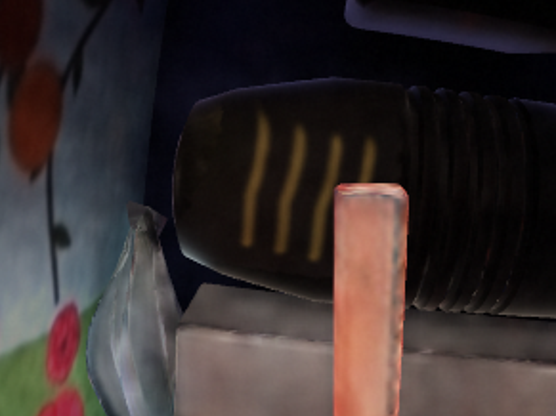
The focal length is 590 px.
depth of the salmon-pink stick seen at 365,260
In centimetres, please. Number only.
6.9

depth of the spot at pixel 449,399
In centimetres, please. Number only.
11.6

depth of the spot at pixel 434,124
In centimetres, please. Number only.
10.5

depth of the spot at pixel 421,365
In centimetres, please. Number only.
11.5

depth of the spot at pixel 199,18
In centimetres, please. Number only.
14.3

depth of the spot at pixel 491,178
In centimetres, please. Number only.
10.1

